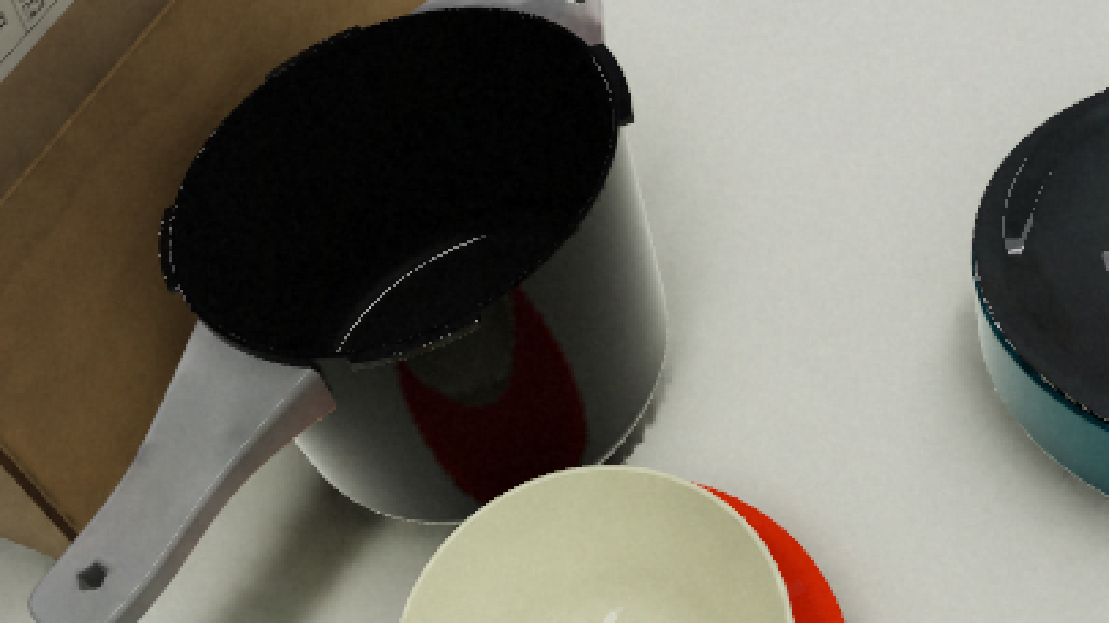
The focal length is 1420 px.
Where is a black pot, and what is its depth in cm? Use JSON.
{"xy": [326, 258], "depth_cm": 41.2}
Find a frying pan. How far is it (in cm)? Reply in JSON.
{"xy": [1042, 419], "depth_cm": 31.0}
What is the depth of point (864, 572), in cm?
31.7
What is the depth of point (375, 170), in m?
0.41
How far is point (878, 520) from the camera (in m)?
0.33
